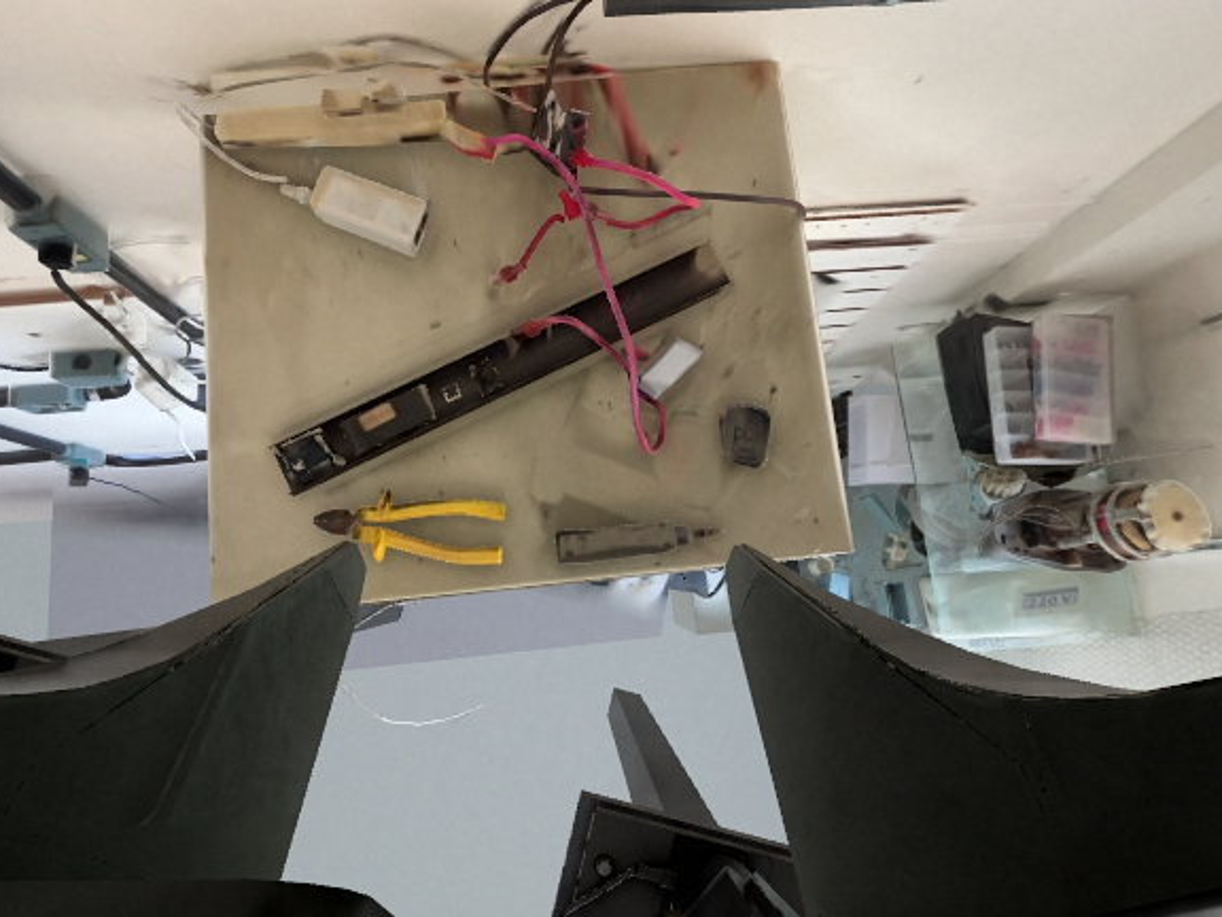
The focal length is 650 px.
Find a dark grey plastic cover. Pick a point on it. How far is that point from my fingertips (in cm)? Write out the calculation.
Where the fingertips would meet: at (545, 537), depth ≈ 14.6 cm
Dark grey plastic cover: at (739, 434), depth ≈ 57.0 cm
Forward = object depth − fingertip depth = 57.0 − 14.6 = 42.4 cm
Right of the fingertips ≈ 14.7 cm
Down from the fingertips ≈ -3.9 cm
Total distance = √(forward² + right² + down²) = √(42.4² + 14.7² + (-3.9)²) = 45.0 cm
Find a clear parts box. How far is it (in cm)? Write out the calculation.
Position in the image: (1053, 387)
Edges: (1049, 314), (1049, 464)
Apparent size = 464 − 314 = 150 px
True size ≈ 24.3 cm
Depth = focal length × true size ÷ apparent size = 650 × 24.3 ÷ 150 = 105.3 cm
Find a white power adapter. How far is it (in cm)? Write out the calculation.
Position in the image: (359, 196)
Edges: (299, 186), (426, 230)
Apparent size = √((426 − 299)² + (230 − 186)²) = 134 px
True size ≈ 12.0 cm
Depth = focal length × true size ÷ apparent size = 650 × 12.0 ÷ 134 = 58.2 cm
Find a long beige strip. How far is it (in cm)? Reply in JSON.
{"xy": [391, 115], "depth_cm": 59.1}
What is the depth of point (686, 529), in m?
0.546
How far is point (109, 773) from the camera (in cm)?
7.0
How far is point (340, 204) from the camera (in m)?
0.573
